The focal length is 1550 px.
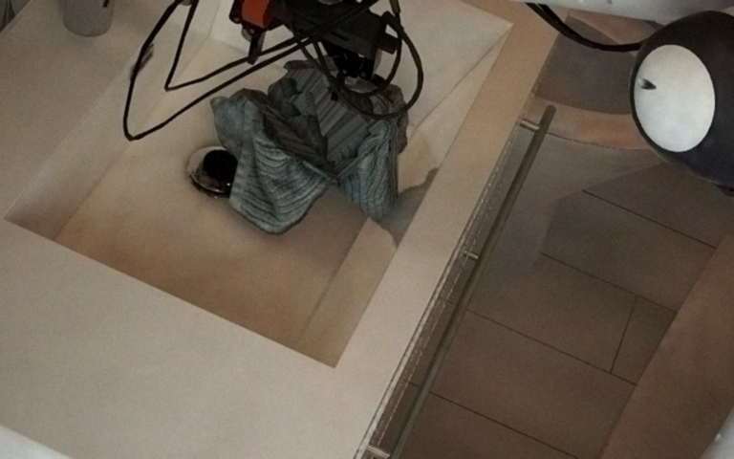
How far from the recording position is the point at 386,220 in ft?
5.214

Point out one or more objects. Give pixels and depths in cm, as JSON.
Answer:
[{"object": "gray towel", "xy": [302, 133], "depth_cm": 162.6}]

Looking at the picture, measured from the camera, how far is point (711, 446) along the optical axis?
105.6cm

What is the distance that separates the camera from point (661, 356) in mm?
2659

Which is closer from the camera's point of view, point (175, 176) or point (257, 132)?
point (257, 132)

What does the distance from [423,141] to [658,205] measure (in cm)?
131.2

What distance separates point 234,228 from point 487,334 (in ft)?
3.486

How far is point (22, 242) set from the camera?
1382 mm

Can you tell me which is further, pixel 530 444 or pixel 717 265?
pixel 717 265

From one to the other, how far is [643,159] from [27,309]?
4.277 ft

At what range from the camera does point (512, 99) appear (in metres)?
1.659

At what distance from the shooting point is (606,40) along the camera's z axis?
8.377ft

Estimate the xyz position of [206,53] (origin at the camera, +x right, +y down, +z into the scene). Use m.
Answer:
(-0.185, -0.204, 1.789)

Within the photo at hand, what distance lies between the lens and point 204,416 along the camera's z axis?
130.1cm

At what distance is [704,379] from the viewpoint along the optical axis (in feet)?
8.675

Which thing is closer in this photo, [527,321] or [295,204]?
[295,204]

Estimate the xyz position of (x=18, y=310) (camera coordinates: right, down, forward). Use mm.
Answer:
(-300, 70, 1332)

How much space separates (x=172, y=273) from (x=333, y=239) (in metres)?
0.181
